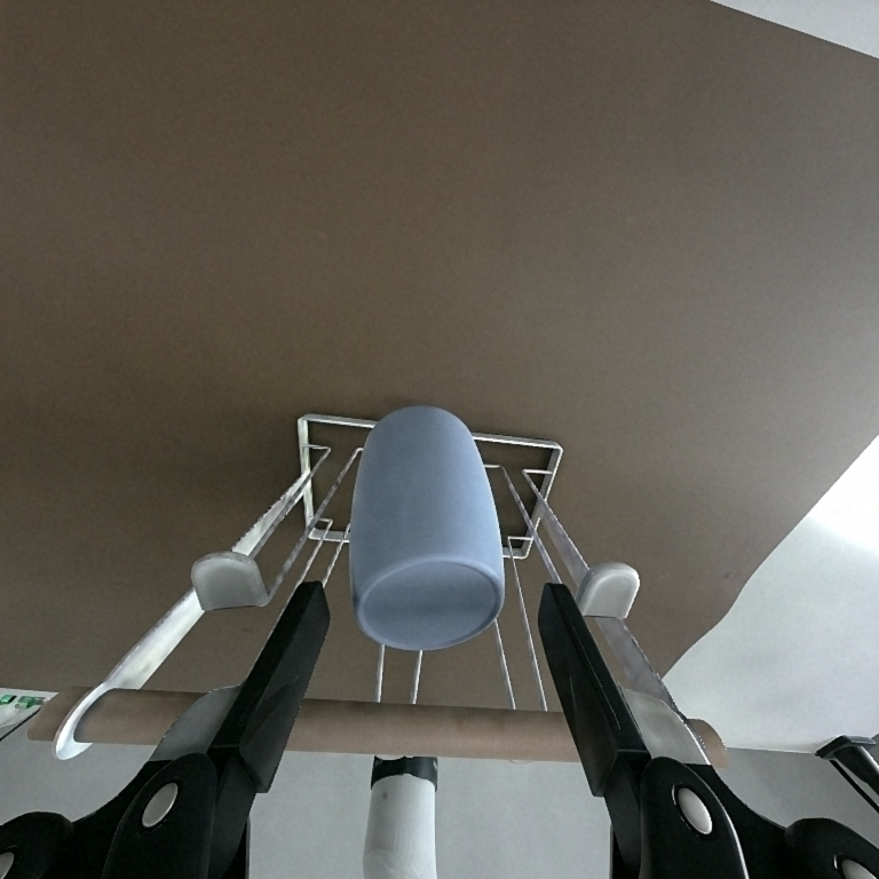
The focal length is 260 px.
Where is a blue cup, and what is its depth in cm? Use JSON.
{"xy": [418, 586], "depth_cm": 8.4}
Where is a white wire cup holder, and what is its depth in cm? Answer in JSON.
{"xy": [346, 718], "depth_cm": 9.4}
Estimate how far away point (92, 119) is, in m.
0.157
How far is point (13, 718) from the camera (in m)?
0.501
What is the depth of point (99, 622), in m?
0.330
